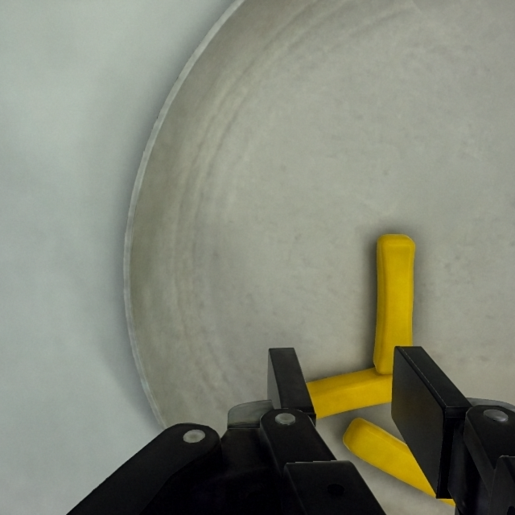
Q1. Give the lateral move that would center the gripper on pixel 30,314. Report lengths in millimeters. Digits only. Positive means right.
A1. -109

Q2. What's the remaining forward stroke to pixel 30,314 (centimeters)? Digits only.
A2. 7.4

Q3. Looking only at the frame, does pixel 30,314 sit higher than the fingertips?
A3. yes

